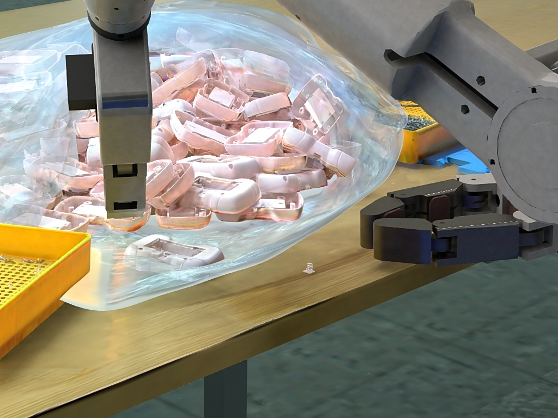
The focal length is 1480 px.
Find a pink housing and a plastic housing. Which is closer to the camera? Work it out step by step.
Pink housing: at (224, 99), depth ~ 166.7 cm
Plastic housing: at (200, 254), depth ~ 133.5 cm
Depths: 133.5 < 166.7
Closer: plastic housing
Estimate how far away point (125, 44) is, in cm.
108.7
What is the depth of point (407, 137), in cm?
163.3
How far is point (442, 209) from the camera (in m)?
1.387
